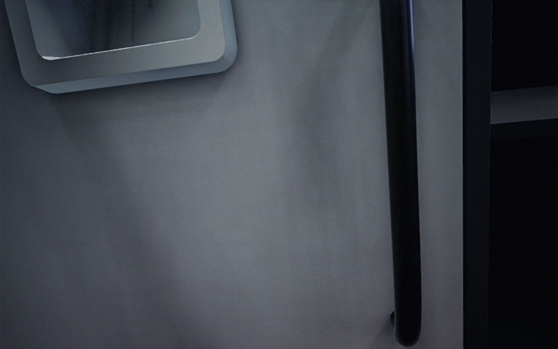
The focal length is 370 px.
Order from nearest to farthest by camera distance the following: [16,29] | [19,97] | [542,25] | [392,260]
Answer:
1. [392,260]
2. [16,29]
3. [19,97]
4. [542,25]

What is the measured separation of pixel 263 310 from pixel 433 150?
12.7cm

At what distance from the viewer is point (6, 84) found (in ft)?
0.670

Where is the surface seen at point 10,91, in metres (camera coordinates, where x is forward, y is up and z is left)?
(0.205, 0.046, 0.149)

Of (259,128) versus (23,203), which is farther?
(23,203)

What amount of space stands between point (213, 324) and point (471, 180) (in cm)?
16.4

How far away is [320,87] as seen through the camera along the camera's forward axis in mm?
177

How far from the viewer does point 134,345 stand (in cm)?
23.4

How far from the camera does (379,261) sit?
19.4 cm

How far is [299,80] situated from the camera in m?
0.178

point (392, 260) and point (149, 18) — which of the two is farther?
point (149, 18)

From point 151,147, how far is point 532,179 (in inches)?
16.47

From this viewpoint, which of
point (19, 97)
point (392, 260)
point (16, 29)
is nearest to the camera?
point (392, 260)

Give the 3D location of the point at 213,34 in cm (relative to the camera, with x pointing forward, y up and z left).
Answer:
(16.7, 6.4, 3.0)

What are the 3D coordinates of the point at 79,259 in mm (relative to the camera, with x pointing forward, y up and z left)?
(225, -52, 122)

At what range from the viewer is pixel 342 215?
19.1 centimetres

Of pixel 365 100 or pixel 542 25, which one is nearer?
pixel 365 100

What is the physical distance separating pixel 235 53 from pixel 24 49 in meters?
0.106

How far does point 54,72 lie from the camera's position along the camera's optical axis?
18.4cm

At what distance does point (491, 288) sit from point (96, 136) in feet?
1.137

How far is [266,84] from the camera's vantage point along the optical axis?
0.594 feet

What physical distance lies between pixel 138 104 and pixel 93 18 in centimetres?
6.6

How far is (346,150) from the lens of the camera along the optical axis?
18.2 cm
